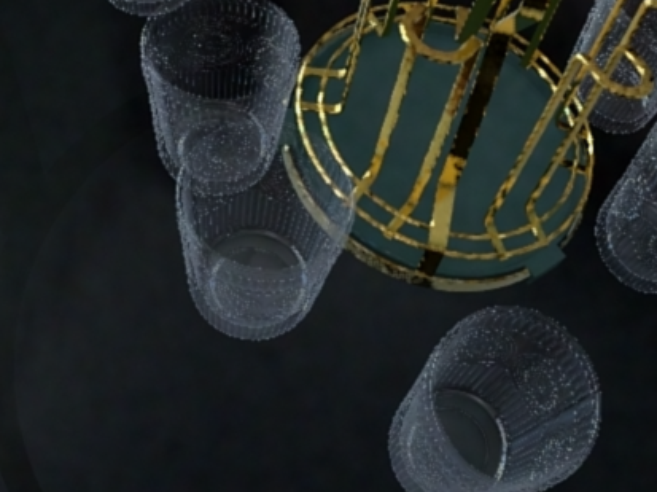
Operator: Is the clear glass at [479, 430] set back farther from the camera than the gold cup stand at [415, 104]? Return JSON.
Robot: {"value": false}
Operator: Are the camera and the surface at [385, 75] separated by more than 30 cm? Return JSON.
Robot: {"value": true}
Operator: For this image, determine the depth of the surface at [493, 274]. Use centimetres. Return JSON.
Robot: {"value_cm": 43.5}
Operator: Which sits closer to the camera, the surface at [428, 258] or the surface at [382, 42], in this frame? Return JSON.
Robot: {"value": "surface at [428, 258]"}
